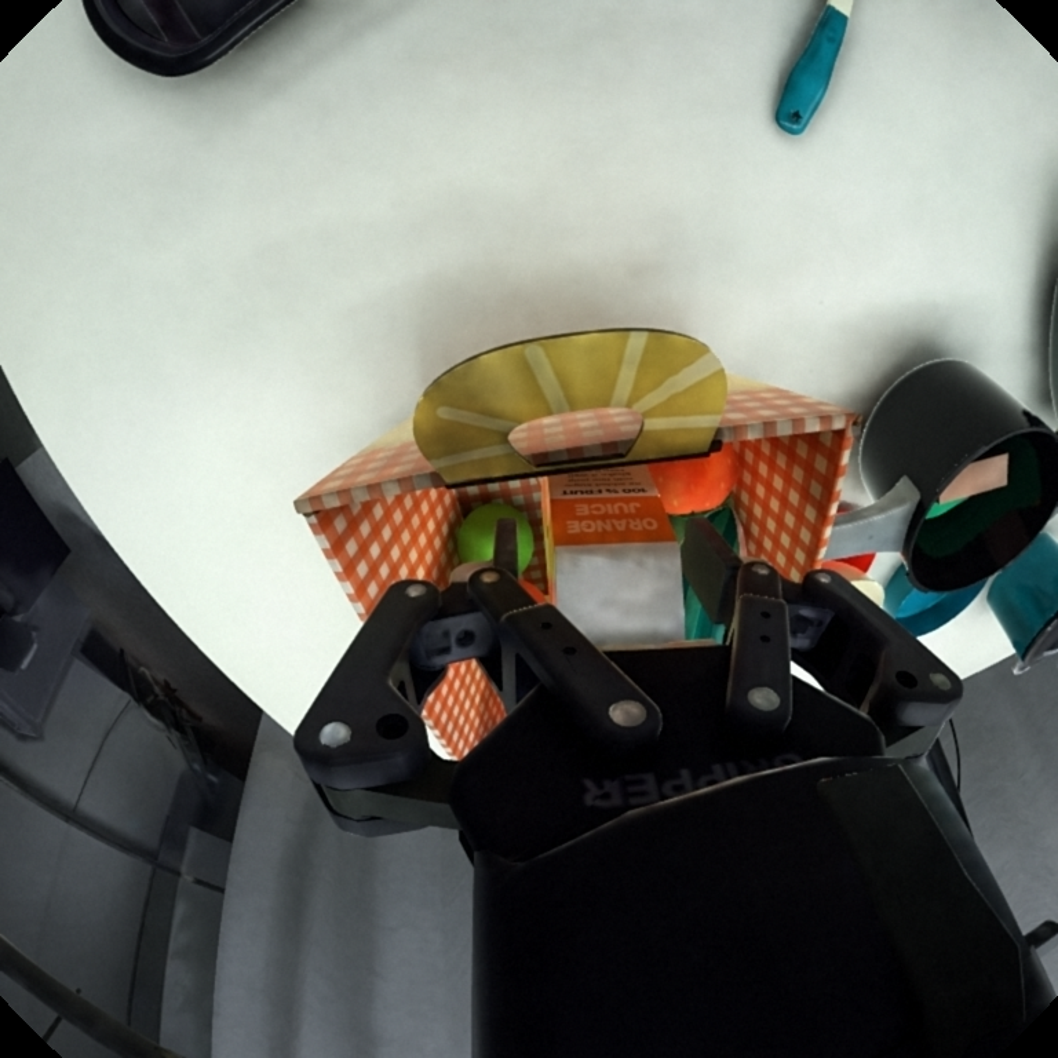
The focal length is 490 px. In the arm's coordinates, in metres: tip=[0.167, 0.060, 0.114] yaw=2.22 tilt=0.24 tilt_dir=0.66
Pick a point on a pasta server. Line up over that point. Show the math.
Pasta server: pixel (809, 80)
Spot straight below the gripper: (585, 469)
Gap right in the picture ≈ 0.089 m
Gap up in the picture ≈ 0.182 m
Picture right, in the arm's axes = (cos(yaw), sin(yaw)) = (cos(2.22), sin(2.22)) = (-0.605, 0.797)
Picture up, in the arm's axes = (-sin(yaw), cos(yaw)) = (-0.797, -0.605)
Move = gap right × picture right + gap up × picture up = 0.089 × (-0.605, 0.797) + 0.182 × (-0.797, -0.605) = (-0.199, -0.039) m
New position = tip + move = (0.167, 0.060) + (-0.199, -0.039) = (-0.032, 0.021) m
Length of the move = √((-0.199)² + (-0.039)²) = 0.203 m
Lined up before the move (within 0.02 m)? 0.203 ≥ 0.02, so no
